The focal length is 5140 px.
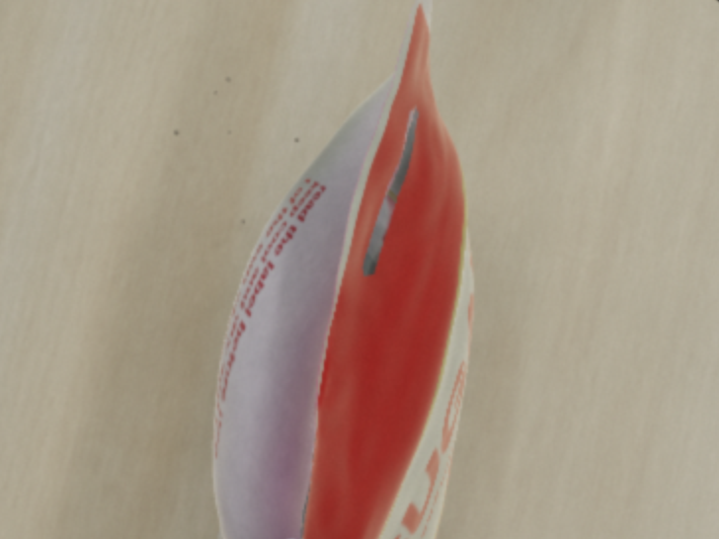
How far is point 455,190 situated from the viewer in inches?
39.80

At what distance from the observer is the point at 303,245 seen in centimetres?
100.4

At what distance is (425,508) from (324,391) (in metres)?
0.10

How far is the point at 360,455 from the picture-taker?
0.98 m

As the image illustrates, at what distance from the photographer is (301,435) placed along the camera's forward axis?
96.6 centimetres

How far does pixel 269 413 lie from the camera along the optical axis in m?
0.98

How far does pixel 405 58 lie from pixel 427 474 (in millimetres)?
108

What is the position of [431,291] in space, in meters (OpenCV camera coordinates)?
(0.014, 0.004, 1.002)

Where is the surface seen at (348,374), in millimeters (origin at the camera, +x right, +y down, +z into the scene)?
(-2, 20, 973)

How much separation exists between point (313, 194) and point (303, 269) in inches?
0.82

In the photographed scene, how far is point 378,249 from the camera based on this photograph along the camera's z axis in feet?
3.78

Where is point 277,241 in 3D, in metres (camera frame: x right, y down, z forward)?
(-0.016, -0.005, 1.011)

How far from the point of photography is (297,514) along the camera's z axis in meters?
0.96

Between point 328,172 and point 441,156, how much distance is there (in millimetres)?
26

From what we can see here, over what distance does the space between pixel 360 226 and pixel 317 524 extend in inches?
2.23

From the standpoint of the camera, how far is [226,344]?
1.01 metres

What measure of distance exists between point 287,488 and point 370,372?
0.03 meters

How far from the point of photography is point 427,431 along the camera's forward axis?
1018 mm
